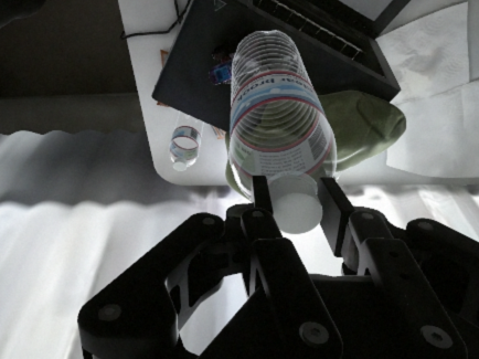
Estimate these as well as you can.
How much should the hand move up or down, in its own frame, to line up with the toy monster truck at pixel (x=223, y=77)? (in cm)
up 2.2 centimetres

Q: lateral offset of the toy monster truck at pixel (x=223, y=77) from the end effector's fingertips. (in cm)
left 4.1 centimetres

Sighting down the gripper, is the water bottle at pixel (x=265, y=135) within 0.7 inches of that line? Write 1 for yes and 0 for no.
0

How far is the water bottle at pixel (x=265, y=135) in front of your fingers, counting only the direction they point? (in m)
0.012 metres

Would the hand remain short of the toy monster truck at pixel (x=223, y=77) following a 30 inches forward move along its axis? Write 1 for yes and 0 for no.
0

